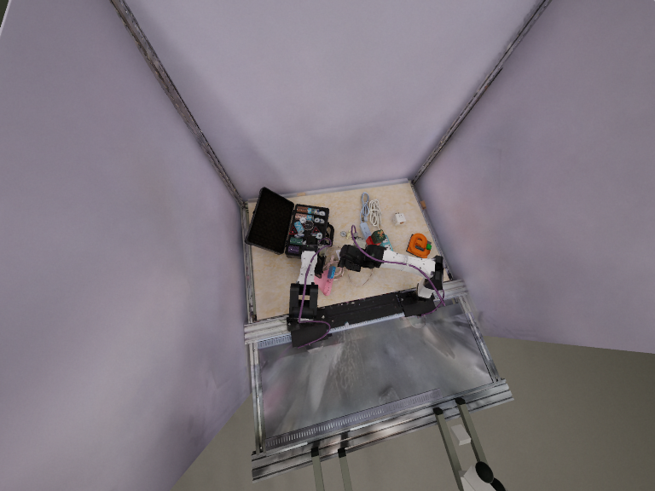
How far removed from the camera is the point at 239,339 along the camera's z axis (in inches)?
35.53

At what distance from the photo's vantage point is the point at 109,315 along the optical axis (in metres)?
0.350

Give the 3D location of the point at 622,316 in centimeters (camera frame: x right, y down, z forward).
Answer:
(86.7, 21.0, 57.5)

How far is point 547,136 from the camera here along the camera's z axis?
0.674m

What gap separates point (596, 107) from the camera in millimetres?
560

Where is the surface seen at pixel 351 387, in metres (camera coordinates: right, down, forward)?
(0.116, 0.677, 0.930)

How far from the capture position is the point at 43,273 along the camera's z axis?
0.906ft

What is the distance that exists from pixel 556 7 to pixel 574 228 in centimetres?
68.5

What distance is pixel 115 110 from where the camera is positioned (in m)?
0.426

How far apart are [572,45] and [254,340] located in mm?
1576

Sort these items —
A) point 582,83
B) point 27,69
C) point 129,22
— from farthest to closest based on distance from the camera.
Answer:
1. point 582,83
2. point 129,22
3. point 27,69

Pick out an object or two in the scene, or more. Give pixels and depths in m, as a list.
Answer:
- black poker chip case (276, 207): 1.111 m

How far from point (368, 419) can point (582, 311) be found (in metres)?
0.913

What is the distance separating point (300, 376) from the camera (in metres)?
0.931

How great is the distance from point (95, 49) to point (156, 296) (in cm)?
52.7

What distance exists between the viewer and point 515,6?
0.628 m

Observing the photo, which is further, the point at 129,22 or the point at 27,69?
the point at 129,22

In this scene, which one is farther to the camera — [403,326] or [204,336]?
[403,326]
